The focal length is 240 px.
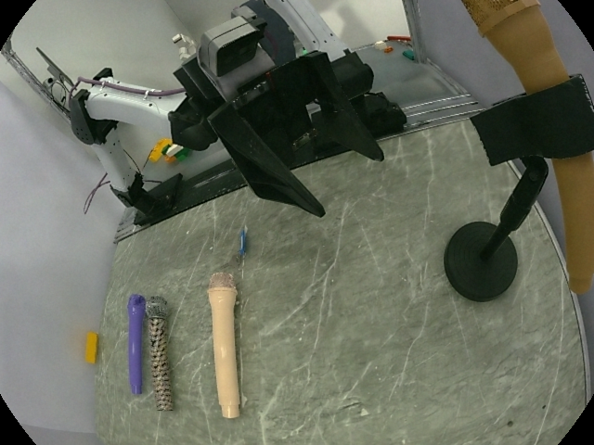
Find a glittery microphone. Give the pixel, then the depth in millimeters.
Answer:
[164, 397], 296 millimeters

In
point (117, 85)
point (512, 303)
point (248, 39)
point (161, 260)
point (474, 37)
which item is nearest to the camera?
point (248, 39)

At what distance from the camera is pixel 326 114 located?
0.230 meters

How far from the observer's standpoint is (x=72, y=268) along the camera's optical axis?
529mm

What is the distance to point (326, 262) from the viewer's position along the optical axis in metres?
0.345

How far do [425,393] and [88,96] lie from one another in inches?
24.53

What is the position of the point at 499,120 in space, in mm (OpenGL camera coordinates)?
(138, 69, -108)

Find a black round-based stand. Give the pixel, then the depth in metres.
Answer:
(540, 118), 0.071 metres

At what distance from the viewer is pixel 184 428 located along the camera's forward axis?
277 millimetres

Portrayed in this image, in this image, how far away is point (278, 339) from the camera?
31.3cm

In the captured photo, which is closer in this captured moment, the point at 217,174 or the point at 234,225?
the point at 234,225

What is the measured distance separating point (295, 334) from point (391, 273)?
0.157 m

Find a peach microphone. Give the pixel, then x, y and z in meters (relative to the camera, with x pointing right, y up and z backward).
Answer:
[221,290], at (-0.117, -0.106, -0.344)

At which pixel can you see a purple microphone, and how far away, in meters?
(135, 338), 0.389 meters

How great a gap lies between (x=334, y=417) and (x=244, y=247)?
0.319 m

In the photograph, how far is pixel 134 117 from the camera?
10.78 inches

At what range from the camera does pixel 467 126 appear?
0.352m

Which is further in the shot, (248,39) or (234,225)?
(234,225)

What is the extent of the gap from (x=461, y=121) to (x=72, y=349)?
47.28 inches

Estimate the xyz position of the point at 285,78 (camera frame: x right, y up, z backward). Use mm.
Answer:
(-11, 133, -190)

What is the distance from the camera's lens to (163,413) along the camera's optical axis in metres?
0.306
